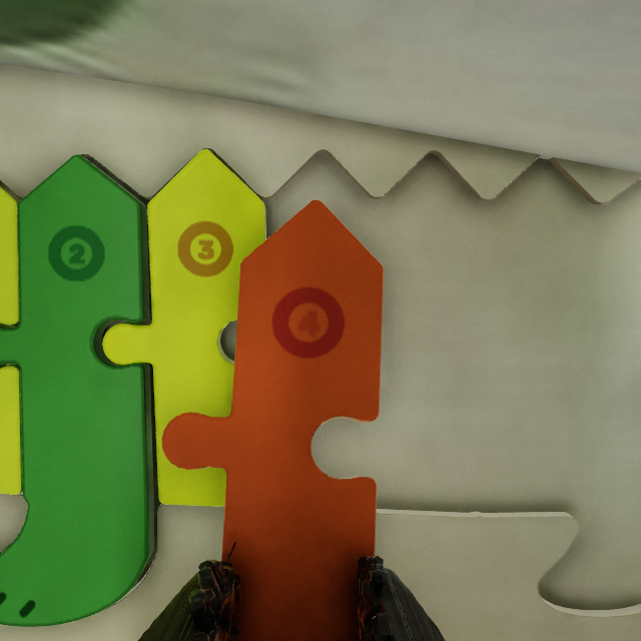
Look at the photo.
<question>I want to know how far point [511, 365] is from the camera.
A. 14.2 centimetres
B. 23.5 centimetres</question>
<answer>A</answer>
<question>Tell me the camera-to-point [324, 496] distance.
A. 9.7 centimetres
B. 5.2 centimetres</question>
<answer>A</answer>
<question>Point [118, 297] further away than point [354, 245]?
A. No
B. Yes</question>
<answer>B</answer>
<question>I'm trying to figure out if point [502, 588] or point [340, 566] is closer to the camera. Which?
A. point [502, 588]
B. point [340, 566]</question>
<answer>B</answer>
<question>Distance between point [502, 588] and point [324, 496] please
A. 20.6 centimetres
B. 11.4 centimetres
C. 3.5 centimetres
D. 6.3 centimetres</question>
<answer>D</answer>
